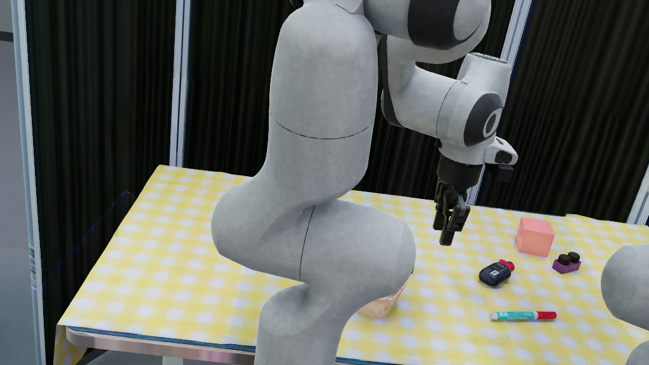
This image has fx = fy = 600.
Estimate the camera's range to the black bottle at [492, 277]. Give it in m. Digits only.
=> 1.32
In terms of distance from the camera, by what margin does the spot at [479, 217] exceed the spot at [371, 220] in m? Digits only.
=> 0.93
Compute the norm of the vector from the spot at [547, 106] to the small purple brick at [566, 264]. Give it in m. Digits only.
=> 0.62
